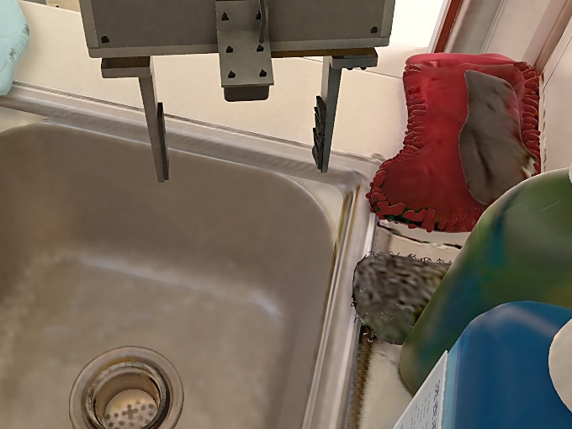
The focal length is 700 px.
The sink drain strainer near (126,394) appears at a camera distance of 29 inches.
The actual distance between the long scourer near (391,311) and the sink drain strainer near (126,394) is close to 14 inches.
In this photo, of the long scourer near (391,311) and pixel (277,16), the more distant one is the long scourer near (391,311).
